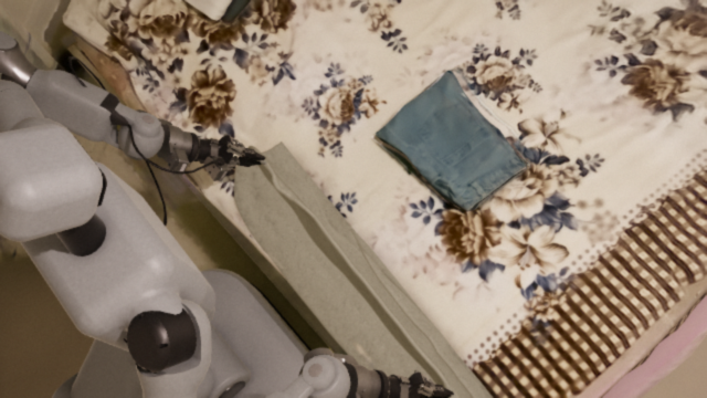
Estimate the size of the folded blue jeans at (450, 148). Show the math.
Physical span ≈ 31.8 cm
Opposite edges: (411, 100), (488, 195)
Span in the image = sqrt((488 - 411)^2 + (195 - 100)^2) = 122 px
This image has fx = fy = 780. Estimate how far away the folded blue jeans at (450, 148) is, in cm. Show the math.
Distance = focal length * physical span / span in the image = 780 * 31.8 / 122 = 203.3 cm
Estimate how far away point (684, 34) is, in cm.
200.0
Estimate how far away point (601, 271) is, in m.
1.798
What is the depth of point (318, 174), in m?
2.032
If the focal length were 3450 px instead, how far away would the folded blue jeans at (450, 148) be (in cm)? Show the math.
Distance = focal length * physical span / span in the image = 3450 * 31.8 / 122 = 899.3 cm
